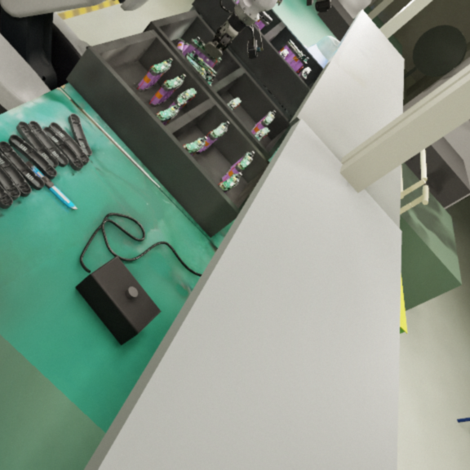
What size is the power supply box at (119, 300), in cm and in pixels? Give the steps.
Real size ~ 13.9 cm
Endpoints: (95, 270), (142, 329)
Size in the image = sqrt((142 - 95)**2 + (329 - 270)**2) = 75 px
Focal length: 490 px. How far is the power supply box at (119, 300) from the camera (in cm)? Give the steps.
Depth = focal length * real size / size in the image = 490 * 13.9 / 75 = 90.8 cm
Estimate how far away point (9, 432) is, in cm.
73.3
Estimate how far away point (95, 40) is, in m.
2.853
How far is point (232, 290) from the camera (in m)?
0.585
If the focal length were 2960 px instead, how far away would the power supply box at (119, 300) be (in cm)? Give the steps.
Depth = focal length * real size / size in the image = 2960 * 13.9 / 75 = 548.6 cm
